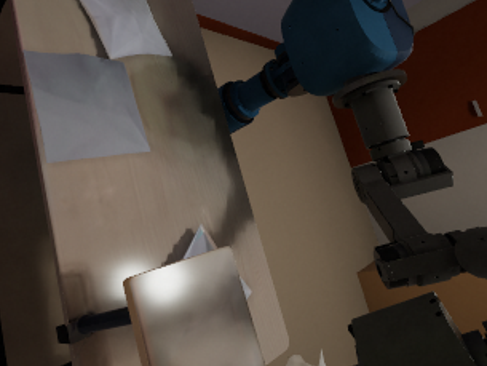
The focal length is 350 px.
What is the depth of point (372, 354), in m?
0.319
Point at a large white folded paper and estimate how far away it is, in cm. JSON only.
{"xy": [123, 3], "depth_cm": 79.2}
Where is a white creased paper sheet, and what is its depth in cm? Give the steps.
Position in the image: (107, 117)
Endpoints: (76, 52), (98, 156)
Apparent size = √((98 - 76)² + (156 - 52)²) = 106 px
Actual size ≈ 21.6 cm
Depth = focal length × actual size / apparent size = 350 × 21.6 / 106 = 71.3 cm
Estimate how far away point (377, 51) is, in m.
0.730
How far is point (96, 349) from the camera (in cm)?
55.6
